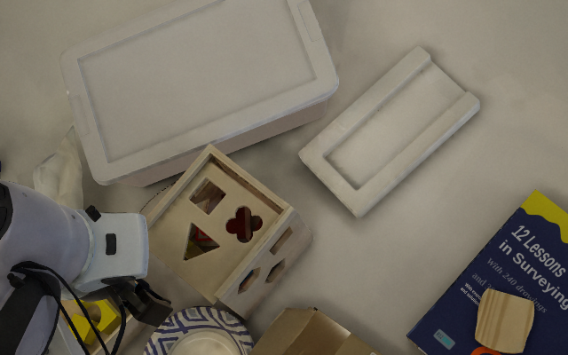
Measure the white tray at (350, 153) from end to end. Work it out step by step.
Physical size ≈ 22.1 cm
Endpoints: (327, 187), (448, 76)
Apparent size = √((448 - 327)² + (187 - 76)²) = 164 px
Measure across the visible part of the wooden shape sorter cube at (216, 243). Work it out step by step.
Physical size ≈ 14.9 cm
Endpoints: (185, 282), (265, 185)
Apparent size = √((265 - 185)² + (282 - 185)²) = 126 px
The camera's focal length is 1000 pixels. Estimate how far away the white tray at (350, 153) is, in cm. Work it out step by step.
Depth = focal length × physical size / apparent size = 1000 × 22.1 / 164 = 134.8 cm
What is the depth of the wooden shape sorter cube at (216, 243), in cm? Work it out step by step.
Depth = focal length × physical size / apparent size = 1000 × 14.9 / 126 = 118.3 cm
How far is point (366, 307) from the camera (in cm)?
126.5
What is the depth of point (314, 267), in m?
1.294
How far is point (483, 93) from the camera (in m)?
1.318
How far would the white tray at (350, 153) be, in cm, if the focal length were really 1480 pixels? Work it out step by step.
Depth = focal length × physical size / apparent size = 1480 × 22.1 / 164 = 199.4 cm
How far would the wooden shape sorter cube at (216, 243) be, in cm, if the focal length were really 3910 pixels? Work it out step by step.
Depth = focal length × physical size / apparent size = 3910 × 14.9 / 126 = 462.4 cm
